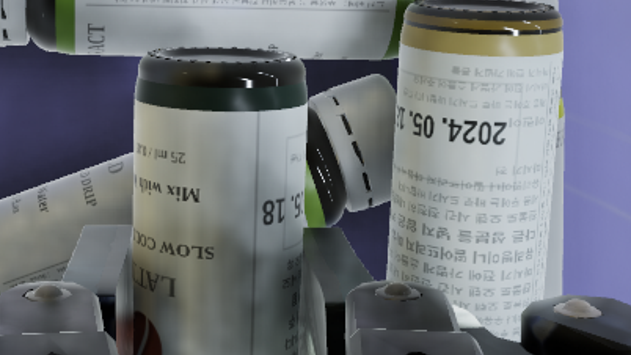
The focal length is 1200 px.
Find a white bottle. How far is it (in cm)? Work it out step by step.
Pixel: (247, 307)
Edges: (132, 245), (302, 247)
Apparent span = sqrt((302 - 132)^2 + (247 - 245)^2) = 170 px
True span: about 2.3 cm
Depth = focal length * true span / apparent span = 1200 * 2.3 / 170 = 16.2 cm
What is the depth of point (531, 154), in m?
0.17
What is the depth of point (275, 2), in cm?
18.8
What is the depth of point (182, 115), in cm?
15.5
